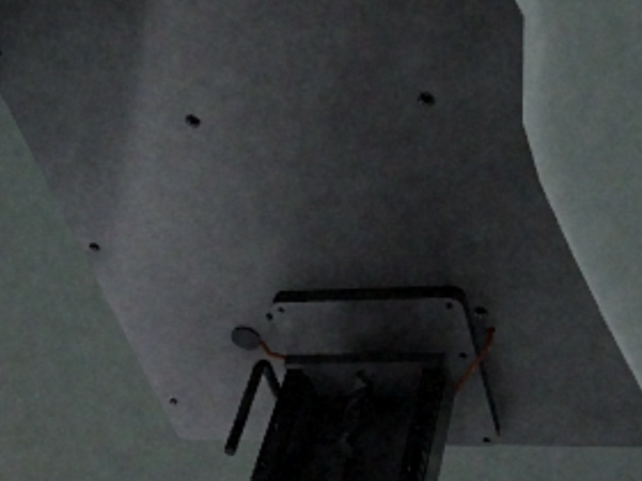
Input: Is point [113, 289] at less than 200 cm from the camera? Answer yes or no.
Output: Yes.
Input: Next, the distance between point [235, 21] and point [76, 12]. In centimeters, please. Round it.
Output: 12 cm.
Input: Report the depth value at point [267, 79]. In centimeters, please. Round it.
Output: 92 cm.
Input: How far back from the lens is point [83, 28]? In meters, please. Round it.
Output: 0.93 m.
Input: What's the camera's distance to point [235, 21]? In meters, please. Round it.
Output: 0.89 m.
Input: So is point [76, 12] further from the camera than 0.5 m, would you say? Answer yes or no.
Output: Yes.
